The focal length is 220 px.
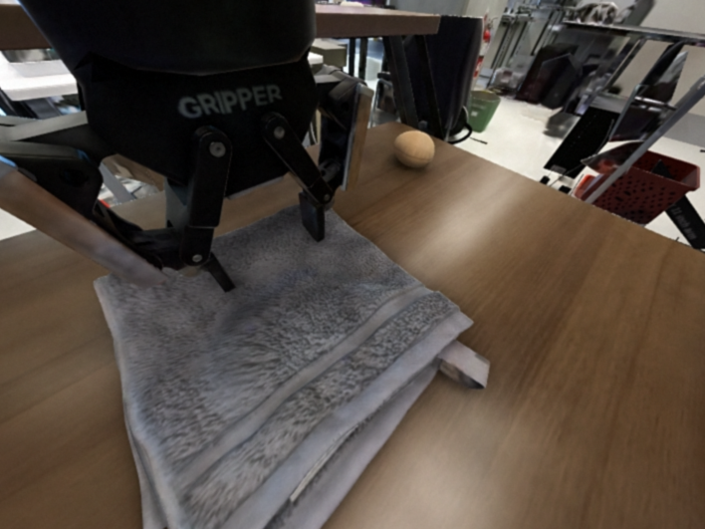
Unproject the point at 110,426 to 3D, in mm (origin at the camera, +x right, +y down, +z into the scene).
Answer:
(-122, 82, 112)

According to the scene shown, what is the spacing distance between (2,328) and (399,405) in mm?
247

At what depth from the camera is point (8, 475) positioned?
0.100 meters

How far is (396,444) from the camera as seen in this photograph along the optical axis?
0.113 meters

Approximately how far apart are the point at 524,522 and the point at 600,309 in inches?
6.37

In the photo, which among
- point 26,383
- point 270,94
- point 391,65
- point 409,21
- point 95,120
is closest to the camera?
point 95,120

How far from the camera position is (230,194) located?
0.107 m

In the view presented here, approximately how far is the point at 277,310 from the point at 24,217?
90 mm

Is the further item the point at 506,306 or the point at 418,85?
the point at 418,85

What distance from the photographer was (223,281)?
0.140 m

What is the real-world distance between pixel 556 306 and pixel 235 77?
242 millimetres

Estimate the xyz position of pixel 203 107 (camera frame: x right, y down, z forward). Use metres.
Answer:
(-0.052, -0.055, 0.079)

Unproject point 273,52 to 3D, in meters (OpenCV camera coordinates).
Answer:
(-0.021, -0.057, 0.062)

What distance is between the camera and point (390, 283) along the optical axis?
0.520 ft

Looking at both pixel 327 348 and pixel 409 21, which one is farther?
pixel 409 21

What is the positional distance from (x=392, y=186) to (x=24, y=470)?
0.317 meters

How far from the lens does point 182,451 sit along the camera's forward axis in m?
0.093

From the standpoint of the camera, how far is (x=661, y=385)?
0.138 meters

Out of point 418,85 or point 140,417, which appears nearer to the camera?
point 140,417

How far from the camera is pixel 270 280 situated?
0.154 m

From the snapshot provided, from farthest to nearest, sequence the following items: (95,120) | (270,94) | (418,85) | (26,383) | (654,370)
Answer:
1. (418,85)
2. (654,370)
3. (26,383)
4. (270,94)
5. (95,120)

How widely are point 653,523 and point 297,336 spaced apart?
19.0cm

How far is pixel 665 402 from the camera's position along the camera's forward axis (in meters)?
0.132
